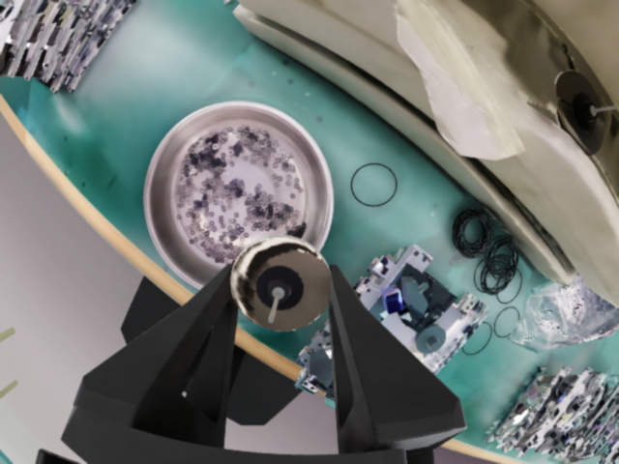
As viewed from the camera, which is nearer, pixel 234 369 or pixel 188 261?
pixel 188 261

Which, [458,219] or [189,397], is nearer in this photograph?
[189,397]

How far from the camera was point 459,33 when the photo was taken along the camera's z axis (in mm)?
73

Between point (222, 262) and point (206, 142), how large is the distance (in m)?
0.088

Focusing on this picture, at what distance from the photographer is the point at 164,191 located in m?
0.187

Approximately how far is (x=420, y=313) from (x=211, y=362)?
11.7 cm

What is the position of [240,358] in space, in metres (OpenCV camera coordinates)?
(-0.186, 0.339, 0.691)

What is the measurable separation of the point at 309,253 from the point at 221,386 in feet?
0.196

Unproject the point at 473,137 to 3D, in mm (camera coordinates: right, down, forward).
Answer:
(54, -31, 78)

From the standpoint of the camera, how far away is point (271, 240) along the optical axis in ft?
0.332

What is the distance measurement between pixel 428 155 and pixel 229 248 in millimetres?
160

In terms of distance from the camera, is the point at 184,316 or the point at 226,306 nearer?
the point at 184,316

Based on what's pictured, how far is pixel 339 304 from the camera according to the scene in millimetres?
82

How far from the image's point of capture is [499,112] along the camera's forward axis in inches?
2.72

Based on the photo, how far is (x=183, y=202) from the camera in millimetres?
193

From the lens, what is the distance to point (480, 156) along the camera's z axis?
3.29 inches

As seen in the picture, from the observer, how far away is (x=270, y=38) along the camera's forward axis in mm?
158
